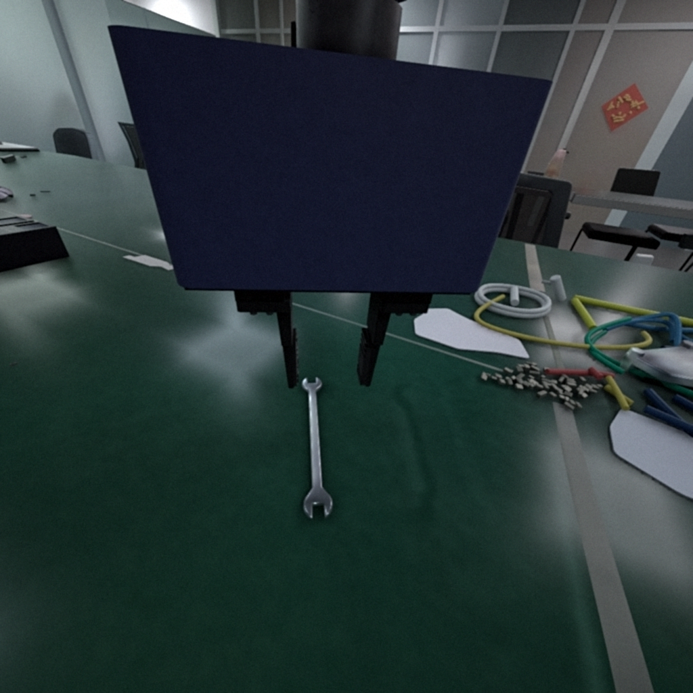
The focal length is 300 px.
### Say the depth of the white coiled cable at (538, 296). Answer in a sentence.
It's roughly 0.441 m from the lens.

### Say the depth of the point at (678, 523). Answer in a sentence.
It's roughly 0.184 m from the lens.

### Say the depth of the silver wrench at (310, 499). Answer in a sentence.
It's roughly 0.174 m from the lens.

